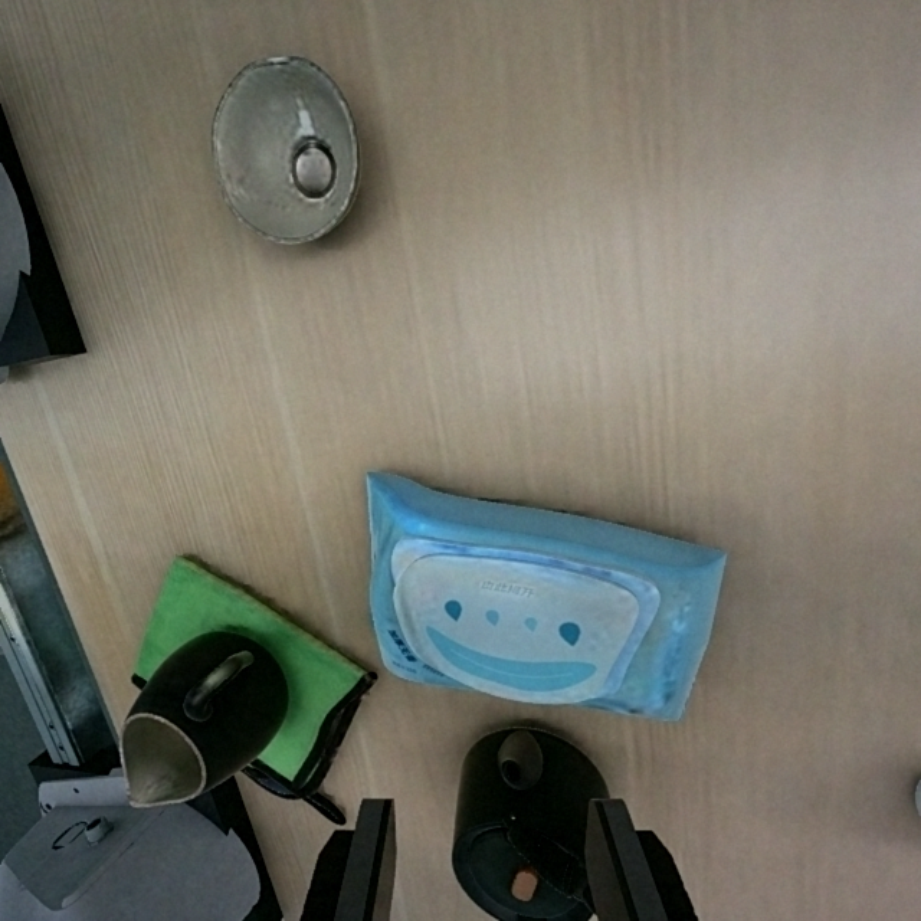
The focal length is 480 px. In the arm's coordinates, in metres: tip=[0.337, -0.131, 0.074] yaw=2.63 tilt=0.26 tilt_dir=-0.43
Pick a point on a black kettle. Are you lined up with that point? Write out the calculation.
Black kettle: at (563, 780)
Going straight down, the gripper lands at: (542, 587)
Offset right in the picture ~ 0.014 m
Offset up in the picture ~ -0.135 m
Picture right, in the arm's axes = (cos(yaw), sin(yaw)) = (cos(2.63), sin(2.63)) = (-0.872, 0.490)
Picture up, in the arm's axes = (-sin(yaw), cos(yaw)) = (-0.490, -0.872)
Move = offset right * picture right + offset up * picture up = 0.014 * (-0.872, 0.490) + (-0.135) * (-0.490, -0.872) = (0.054, 0.125) m
Goal = tip + move = (0.337, -0.131) + (0.054, 0.125) = (0.391, -0.006) m
Distance to move = sqrt(0.054**2 + 0.125**2) = 0.136 m
Lined up (within 0.02 m)? 0.136 >= 0.02, so no
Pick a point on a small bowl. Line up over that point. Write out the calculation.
Small bowl: at (284, 124)
Going straight down, the gripper lands at: (542, 587)
Offset right in the picture ~ -0.136 m
Offset up in the picture ~ 0.199 m
Picture right, in the arm's axes = (cos(yaw), sin(yaw)) = (cos(2.63), sin(2.63)) = (-0.872, 0.490)
Picture up, in the arm's axes = (-sin(yaw), cos(yaw)) = (-0.490, -0.872)
Move = offset right * picture right + offset up * picture up = -0.136 * (-0.872, 0.490) + 0.199 * (-0.490, -0.872) = (0.021, -0.240) m
Goal = tip + move = (0.337, -0.131) + (0.021, -0.240) = (0.358, -0.371) m
Distance to move = sqrt(0.021**2 + (-0.240)**2) = 0.241 m
Lined up already (within 0.02 m)? 0.241 >= 0.02, so no
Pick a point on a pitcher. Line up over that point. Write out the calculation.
Pitcher: at (180, 718)
Going straight down, the gripper lands at: (542, 587)
Offset right in the picture ~ -0.195 m
Offset up in the picture ~ -0.104 m
Picture right, in the arm's axes = (cos(yaw), sin(yaw)) = (cos(2.63), sin(2.63)) = (-0.872, 0.490)
Picture up, in the arm's axes = (-sin(yaw), cos(yaw)) = (-0.490, -0.872)
Move = offset right * picture right + offset up * picture up = -0.195 * (-0.872, 0.490) + (-0.104) * (-0.490, -0.872) = (0.221, -0.005) m
Goal = tip + move = (0.337, -0.131) + (0.221, -0.005) = (0.558, -0.136) m
Distance to move = sqrt(0.221**2 + (-0.005)**2) = 0.221 m
Lined up already (within 0.02 m)? 0.221 >= 0.02, so no
